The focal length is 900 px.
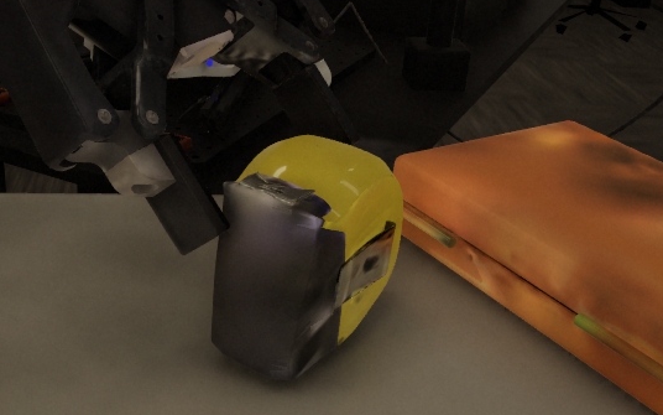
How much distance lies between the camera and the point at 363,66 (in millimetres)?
1176

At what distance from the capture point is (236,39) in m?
0.360

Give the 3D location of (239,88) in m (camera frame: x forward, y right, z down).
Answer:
(0.950, -0.098, -0.126)

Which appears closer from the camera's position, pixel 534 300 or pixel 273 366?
pixel 273 366

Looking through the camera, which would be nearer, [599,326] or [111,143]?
[111,143]

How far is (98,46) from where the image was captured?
12.48 inches

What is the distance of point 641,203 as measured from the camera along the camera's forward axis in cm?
41.0

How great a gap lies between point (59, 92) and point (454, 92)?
87.9 cm

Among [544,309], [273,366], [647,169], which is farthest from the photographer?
[647,169]

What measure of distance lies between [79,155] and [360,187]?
9.5cm

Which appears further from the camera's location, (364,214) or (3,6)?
(364,214)

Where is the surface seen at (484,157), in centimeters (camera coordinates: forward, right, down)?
(44.3, 7.5, -2.4)

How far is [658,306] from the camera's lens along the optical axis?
33.1 cm

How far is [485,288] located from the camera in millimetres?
396

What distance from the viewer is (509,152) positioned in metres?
0.451

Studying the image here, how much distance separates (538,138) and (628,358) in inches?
6.69

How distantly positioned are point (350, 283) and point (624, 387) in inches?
4.44

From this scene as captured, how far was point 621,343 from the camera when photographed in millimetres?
334

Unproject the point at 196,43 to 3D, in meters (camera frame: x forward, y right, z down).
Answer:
(0.326, -0.049, -0.060)

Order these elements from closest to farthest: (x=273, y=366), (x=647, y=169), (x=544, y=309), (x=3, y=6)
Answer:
(x=3, y=6) → (x=273, y=366) → (x=544, y=309) → (x=647, y=169)

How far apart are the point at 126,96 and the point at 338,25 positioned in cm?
106.8

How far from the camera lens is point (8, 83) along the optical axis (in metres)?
0.286

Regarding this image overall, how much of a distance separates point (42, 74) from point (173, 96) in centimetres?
71.6
